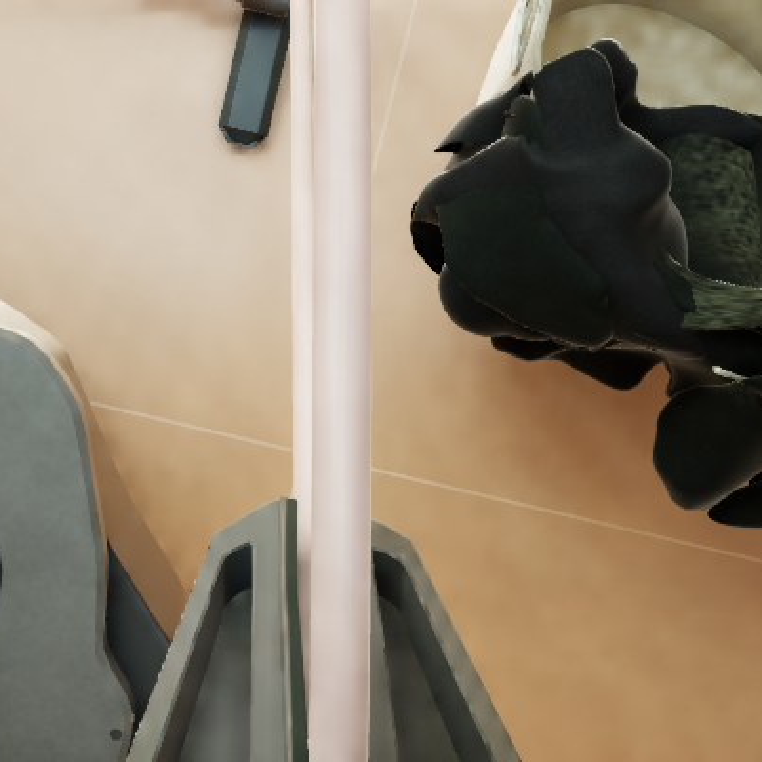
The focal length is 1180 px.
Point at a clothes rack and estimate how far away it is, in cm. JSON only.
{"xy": [267, 61], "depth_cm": 95.9}
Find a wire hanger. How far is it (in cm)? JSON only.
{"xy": [340, 528], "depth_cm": 7.2}
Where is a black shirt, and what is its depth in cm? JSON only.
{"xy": [593, 197], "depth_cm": 64.1}
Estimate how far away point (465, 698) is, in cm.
9.6
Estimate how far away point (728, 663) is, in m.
1.046
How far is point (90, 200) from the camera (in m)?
0.982
